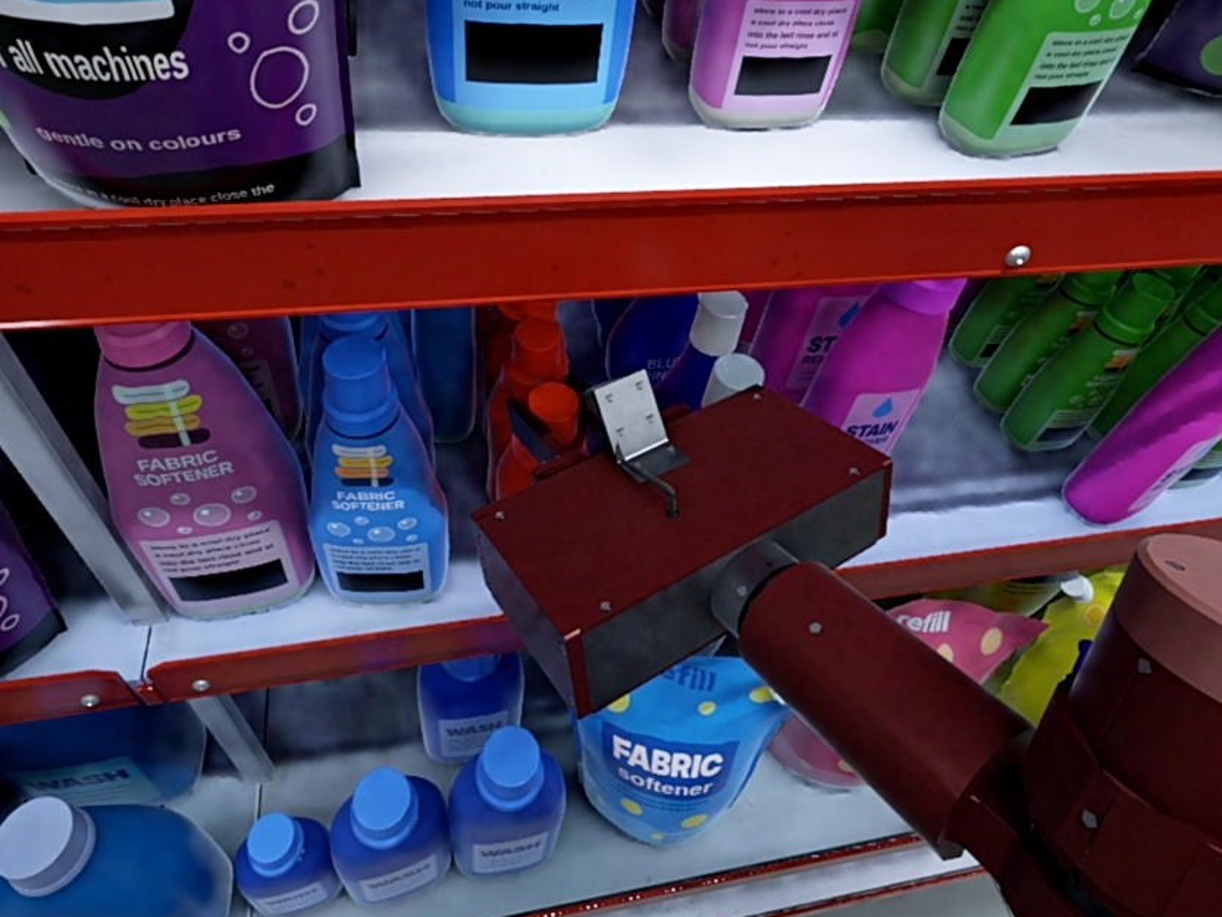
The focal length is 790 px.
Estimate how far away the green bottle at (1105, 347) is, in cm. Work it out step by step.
True span ≈ 16.7 cm
Opposite edges: (1020, 448), (1164, 280)
Span in the image = sqrt((1164 - 1020)^2 + (448 - 280)^2) = 221 px
Depth = focal length * true span / span in the image = 790 * 16.7 / 221 = 59.7 cm
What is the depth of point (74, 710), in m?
0.478
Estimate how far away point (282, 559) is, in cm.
47.3
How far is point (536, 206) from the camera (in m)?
0.270
